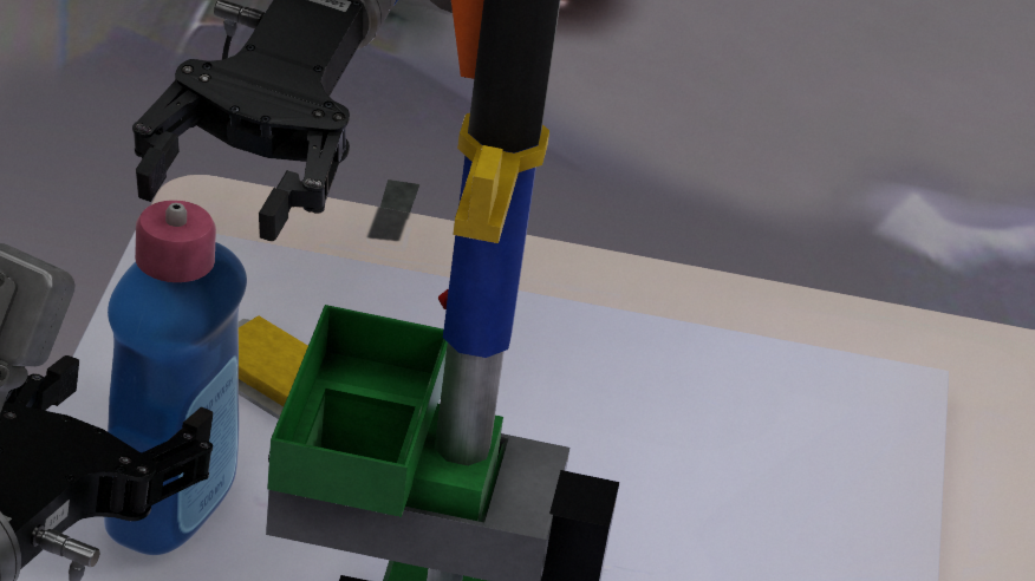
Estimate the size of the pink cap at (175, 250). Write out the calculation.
Physical size ≈ 3.9 cm
Endpoints: (175, 200), (175, 282)
Apparent size = 282 - 200 = 82 px
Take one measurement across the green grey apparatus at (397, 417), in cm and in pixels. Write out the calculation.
Physical size ≈ 10.0 cm
Endpoints: (288, 395), (500, 439)
Apparent size = √((500 - 288)² + (439 - 395)²) = 217 px
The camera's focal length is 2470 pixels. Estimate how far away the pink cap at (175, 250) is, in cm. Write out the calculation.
Distance = focal length · physical size / apparent size = 2470 · 3.9 / 82 = 117.5 cm
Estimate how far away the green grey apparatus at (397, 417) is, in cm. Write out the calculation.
Distance = focal length · physical size / apparent size = 2470 · 10.0 / 217 = 113.8 cm
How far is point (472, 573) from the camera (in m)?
1.118
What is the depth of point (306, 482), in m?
1.073
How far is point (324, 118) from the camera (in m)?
1.214
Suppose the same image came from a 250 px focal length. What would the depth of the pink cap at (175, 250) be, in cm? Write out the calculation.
Distance = focal length · physical size / apparent size = 250 · 3.9 / 82 = 11.9 cm
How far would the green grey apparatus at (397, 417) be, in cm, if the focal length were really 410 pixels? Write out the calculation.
Distance = focal length · physical size / apparent size = 410 · 10.0 / 217 = 18.9 cm
